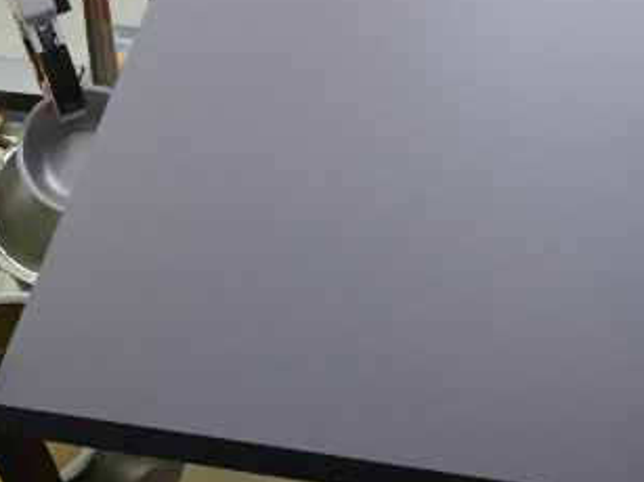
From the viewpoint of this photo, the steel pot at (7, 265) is 185.2 cm away.
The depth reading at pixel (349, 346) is 101.0 cm.
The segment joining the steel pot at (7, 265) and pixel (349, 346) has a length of 93.2 cm.
